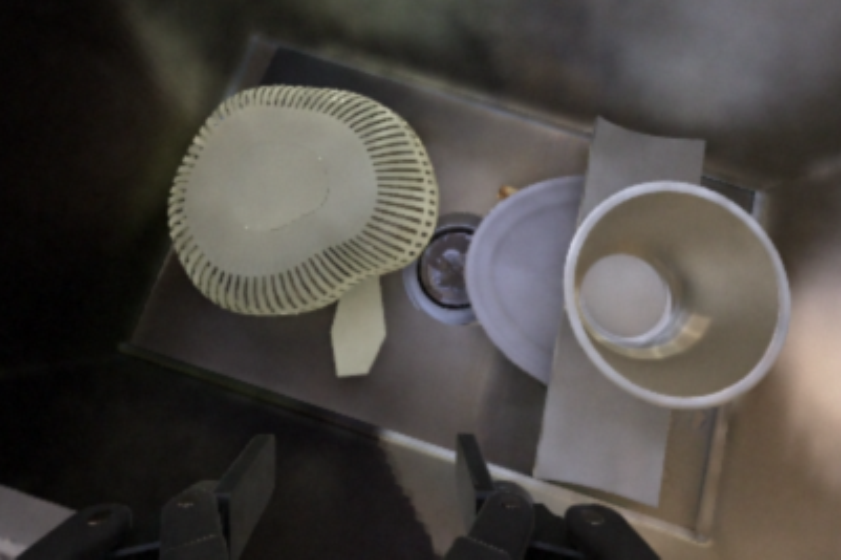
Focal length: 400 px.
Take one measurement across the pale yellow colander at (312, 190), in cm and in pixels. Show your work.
Physical span ≈ 18.2 cm
Edges: (251, 314), (360, 96)
Apparent span = sqrt((360 - 251)^2 + (314 - 96)^2) = 244 px
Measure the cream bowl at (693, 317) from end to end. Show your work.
Physical span ≈ 15.4 cm
Edges: (592, 211), (760, 380)
Apparent span = sqrt((760 - 592)^2 + (380 - 211)^2) = 238 px
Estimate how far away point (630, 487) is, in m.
0.31
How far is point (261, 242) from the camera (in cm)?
26.0
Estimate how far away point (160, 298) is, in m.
0.38
